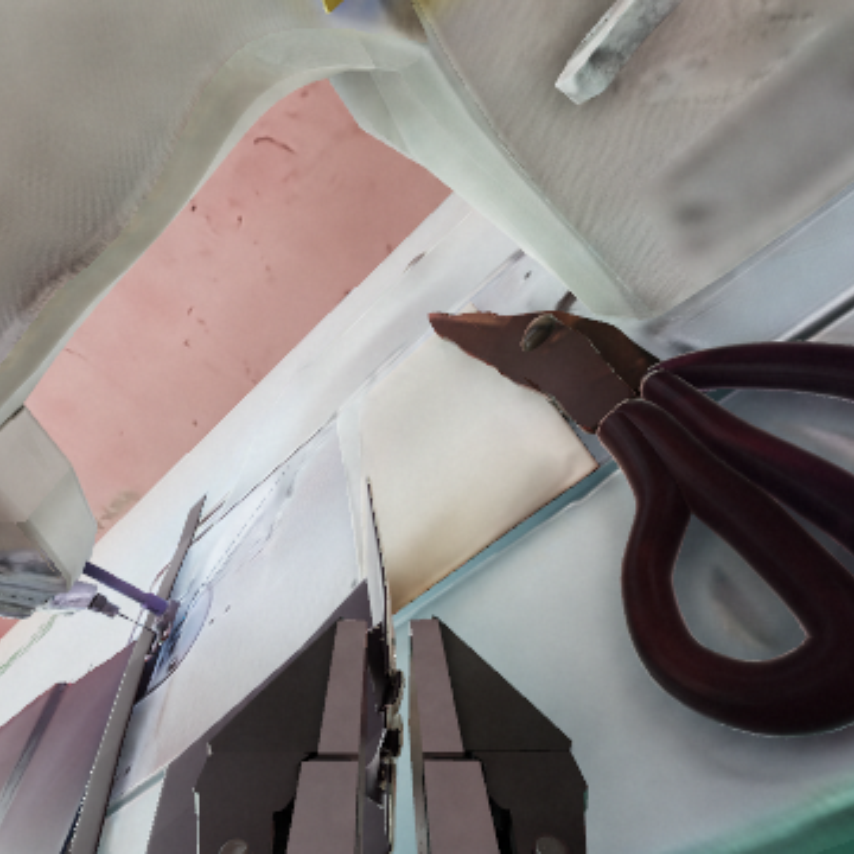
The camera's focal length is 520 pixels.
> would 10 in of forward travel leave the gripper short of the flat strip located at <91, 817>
nope
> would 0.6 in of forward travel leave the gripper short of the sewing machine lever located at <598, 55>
yep
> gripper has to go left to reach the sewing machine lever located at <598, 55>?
nope
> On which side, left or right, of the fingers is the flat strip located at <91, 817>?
Relative to the gripper, the flat strip located at <91, 817> is on the left.
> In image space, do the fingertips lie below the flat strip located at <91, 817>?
Nope.
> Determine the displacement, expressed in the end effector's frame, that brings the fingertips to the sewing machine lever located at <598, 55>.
Using the gripper's own axes, the move from the fingertips to the sewing machine lever located at <598, 55> is 1.8 in to the right, 5.3 in up and 1.0 in forward.
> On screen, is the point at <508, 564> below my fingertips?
Nope.
